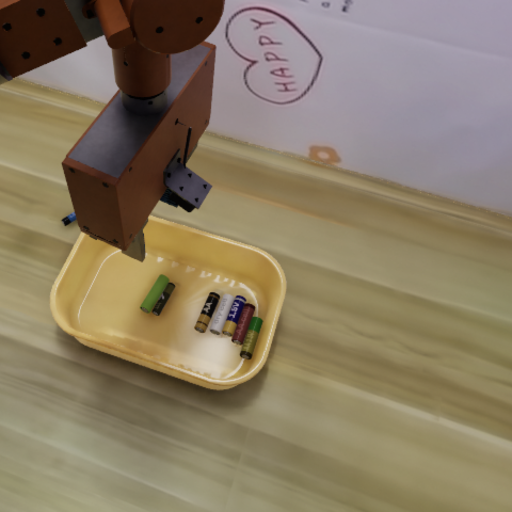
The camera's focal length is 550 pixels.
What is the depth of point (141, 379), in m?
0.619
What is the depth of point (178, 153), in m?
0.453
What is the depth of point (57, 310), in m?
0.594
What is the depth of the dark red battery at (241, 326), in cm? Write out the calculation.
Actual span ≈ 5.1 cm
Edge pixels: (236, 343), (250, 304)
Span in the image = √((250 - 236)² + (343 - 304)²) = 41 px
Distance = focal length · actual span / span in the image = 550 · 5.1 / 41 = 68.4 cm
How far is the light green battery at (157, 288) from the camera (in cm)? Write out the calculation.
Actual span ≈ 5.1 cm
Edge pixels: (144, 311), (165, 275)
Span in the image = √((165 - 144)² + (311 - 275)²) = 42 px
Distance = focal length · actual span / span in the image = 550 · 5.1 / 42 = 66.8 cm
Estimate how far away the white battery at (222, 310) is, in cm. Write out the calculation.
Actual span ≈ 5.2 cm
Edge pixels: (214, 333), (229, 294)
Span in the image = √((229 - 214)² + (333 - 294)²) = 42 px
Distance = focal length · actual span / span in the image = 550 · 5.2 / 42 = 68.1 cm
